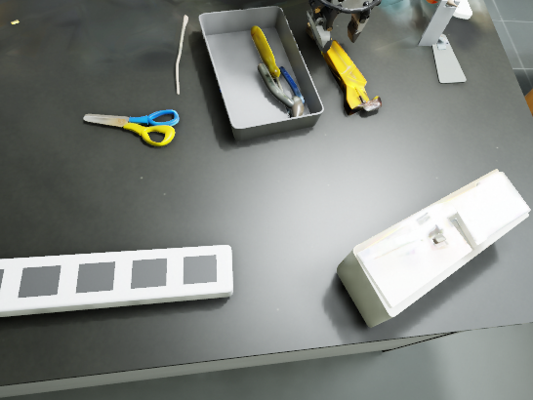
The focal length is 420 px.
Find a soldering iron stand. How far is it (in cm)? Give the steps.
Pixel: (444, 75)
Opposite edges: (435, 10), (445, 83)
Apparent span = √((445 - 435)² + (83 - 10)²) = 74 px
True span ≈ 11.5 cm
Distance = focal length × true span / apparent span = 420 × 11.5 / 74 = 65.3 cm
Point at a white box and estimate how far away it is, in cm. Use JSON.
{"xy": [430, 239], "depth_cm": 46.1}
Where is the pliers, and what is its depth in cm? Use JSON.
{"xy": [297, 104], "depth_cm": 59.3}
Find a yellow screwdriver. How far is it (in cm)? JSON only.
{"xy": [266, 55], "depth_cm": 62.6}
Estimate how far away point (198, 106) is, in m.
0.590
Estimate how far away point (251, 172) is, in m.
0.558
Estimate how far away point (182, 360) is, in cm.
44.4
